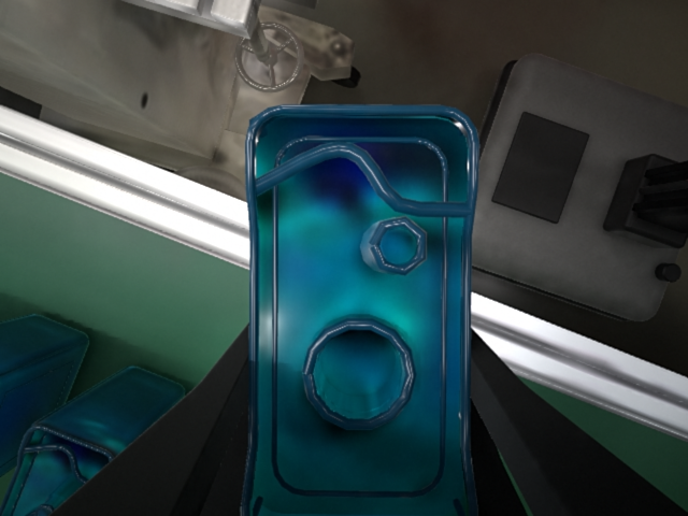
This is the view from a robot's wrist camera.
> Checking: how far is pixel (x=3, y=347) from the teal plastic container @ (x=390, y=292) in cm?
28 cm
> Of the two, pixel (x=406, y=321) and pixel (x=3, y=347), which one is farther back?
pixel (x=3, y=347)
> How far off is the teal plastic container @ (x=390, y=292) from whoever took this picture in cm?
11 cm
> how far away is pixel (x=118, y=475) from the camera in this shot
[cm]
7 cm
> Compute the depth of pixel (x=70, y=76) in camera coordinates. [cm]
49 cm
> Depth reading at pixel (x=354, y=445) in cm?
11 cm
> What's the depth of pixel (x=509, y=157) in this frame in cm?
98 cm
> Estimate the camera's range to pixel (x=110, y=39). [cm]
51 cm
